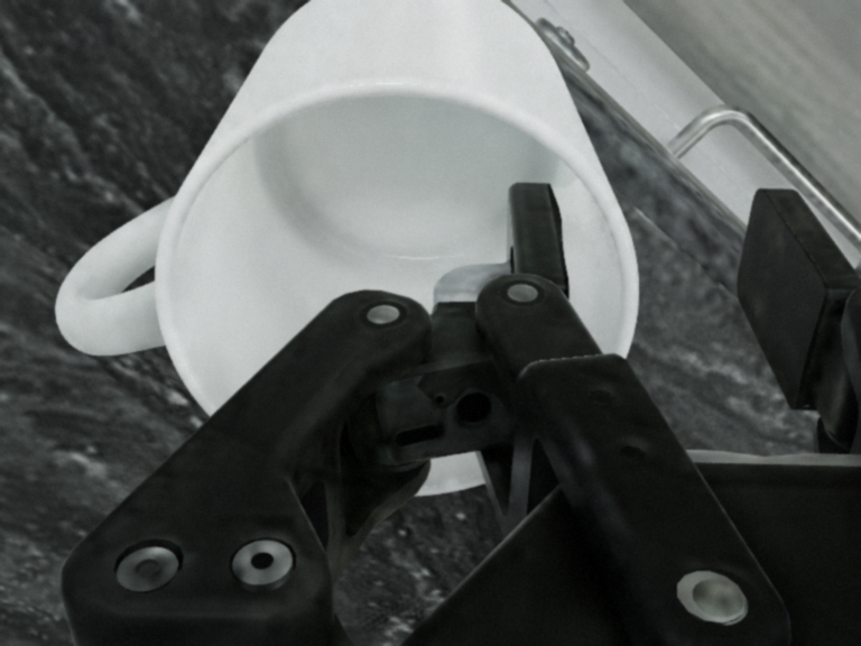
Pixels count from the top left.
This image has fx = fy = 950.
Operator: point (85, 90) relative to the jaws, all three axes please
Robot: left 4.8 inches, up 0.2 inches, forward 2.5 inches
Operator: Is it point (607, 25) or point (658, 255) that's closer to the gripper fingers?
Robot: point (658, 255)
